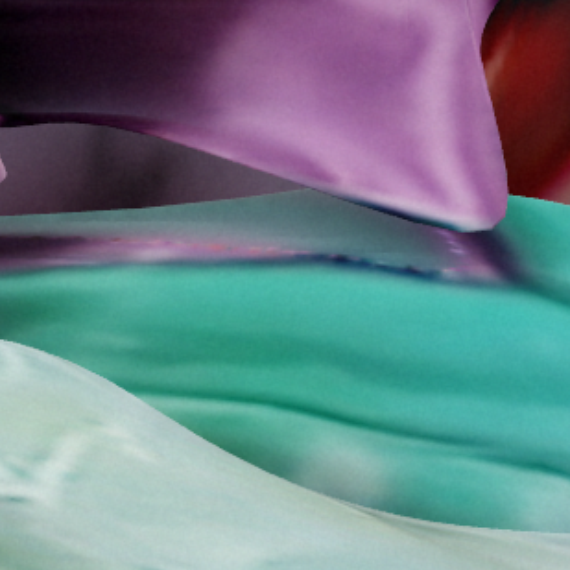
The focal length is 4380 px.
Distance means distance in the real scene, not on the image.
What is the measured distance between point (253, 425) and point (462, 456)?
1.94 inches

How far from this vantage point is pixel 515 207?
3.810 ft

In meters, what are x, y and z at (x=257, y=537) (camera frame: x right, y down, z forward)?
(-0.006, 0.050, 0.868)

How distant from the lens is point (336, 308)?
1.086 metres

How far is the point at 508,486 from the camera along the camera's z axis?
1011 mm

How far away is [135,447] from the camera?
0.908 m

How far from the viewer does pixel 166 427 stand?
948 millimetres

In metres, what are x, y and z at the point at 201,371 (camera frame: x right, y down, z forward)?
(-0.020, 0.021, 1.052)

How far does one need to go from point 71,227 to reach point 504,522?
19.5 centimetres

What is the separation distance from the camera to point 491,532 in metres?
0.949

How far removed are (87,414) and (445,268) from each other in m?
0.210

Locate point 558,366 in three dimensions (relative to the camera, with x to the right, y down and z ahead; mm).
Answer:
(67, 20, 1073)

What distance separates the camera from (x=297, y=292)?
1093 millimetres

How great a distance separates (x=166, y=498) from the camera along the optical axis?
87.6cm

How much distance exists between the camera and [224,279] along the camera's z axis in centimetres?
110.1
